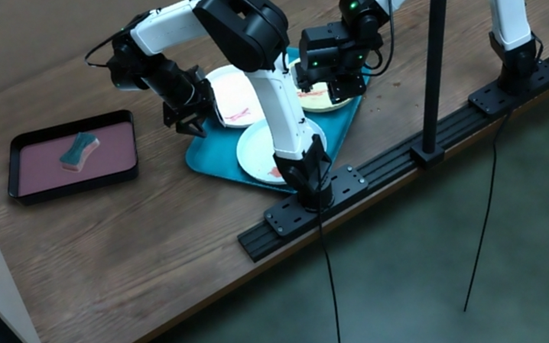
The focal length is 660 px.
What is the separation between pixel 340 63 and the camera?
3.931ft

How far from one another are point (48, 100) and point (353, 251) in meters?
1.017

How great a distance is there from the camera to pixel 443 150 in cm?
125.0

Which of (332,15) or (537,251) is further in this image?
(537,251)

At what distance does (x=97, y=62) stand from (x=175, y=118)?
0.525 meters

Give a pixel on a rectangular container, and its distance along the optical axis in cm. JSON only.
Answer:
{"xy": [25, 180], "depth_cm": 137.8}

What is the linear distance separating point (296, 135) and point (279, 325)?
98.1cm

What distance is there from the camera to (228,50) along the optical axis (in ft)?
3.151

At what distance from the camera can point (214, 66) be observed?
1.566 meters

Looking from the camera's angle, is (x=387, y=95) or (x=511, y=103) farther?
(x=387, y=95)

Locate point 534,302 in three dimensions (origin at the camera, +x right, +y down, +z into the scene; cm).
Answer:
(74.3, 37.5, 187.0)

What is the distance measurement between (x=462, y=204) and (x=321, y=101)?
2.922ft

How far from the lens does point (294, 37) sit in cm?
160.4

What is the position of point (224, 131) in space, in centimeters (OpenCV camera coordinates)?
(-10.8, -8.8, 141.9)

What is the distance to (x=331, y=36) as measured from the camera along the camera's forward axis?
1130mm

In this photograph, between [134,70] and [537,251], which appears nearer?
[134,70]

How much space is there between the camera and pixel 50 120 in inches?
59.45

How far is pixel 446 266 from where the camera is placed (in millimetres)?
1978

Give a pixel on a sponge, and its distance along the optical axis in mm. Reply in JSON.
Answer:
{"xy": [81, 150], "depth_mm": 1393}
